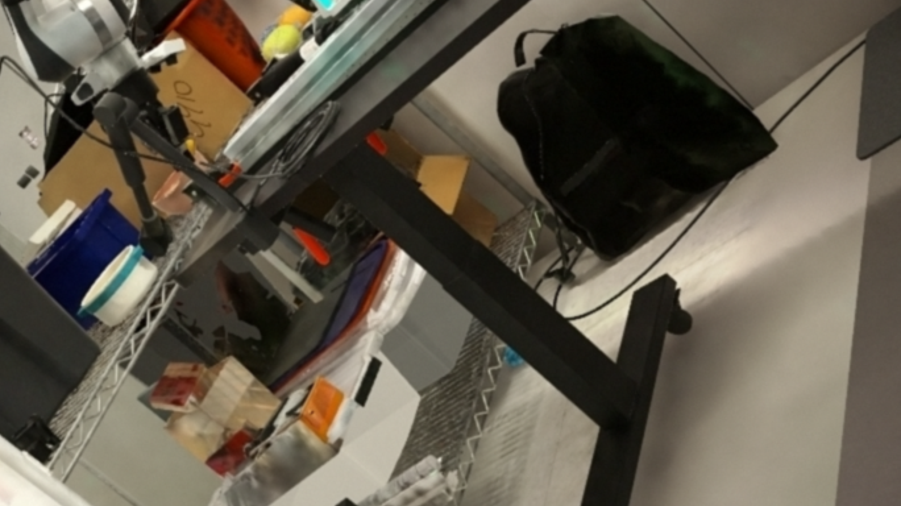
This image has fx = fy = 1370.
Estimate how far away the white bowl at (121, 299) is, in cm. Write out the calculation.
True size ≈ 12.0 cm
Edge pixels: (96, 317), (145, 258)
Size in pixels = √((145 - 96)² + (317 - 258)²) = 77 px
Distance from the camera = focal length × true size / size in pixels = 1370 × 12.0 / 77 = 213.5 cm
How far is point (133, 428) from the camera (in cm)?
340.5
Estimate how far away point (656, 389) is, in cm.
223.1
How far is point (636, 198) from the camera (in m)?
2.570
